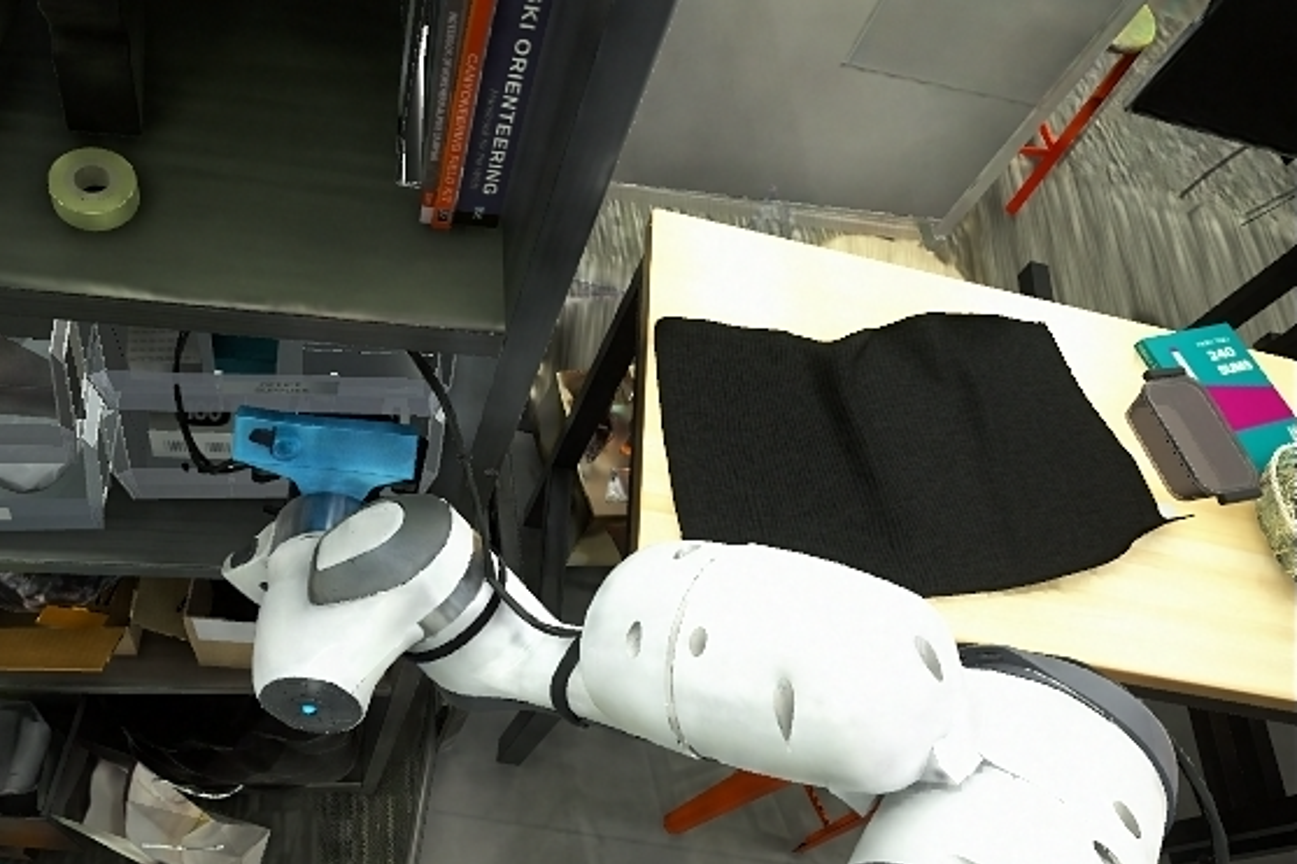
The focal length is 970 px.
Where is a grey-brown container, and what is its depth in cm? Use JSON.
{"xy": [1172, 471], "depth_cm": 134.2}
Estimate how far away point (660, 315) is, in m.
1.297
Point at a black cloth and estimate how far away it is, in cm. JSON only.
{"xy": [916, 404], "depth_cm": 131.4}
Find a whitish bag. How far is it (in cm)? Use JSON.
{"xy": [112, 778], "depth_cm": 153.8}
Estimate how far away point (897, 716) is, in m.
0.400
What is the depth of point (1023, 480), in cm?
129.6
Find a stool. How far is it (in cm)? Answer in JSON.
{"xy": [706, 809], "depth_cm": 176.9}
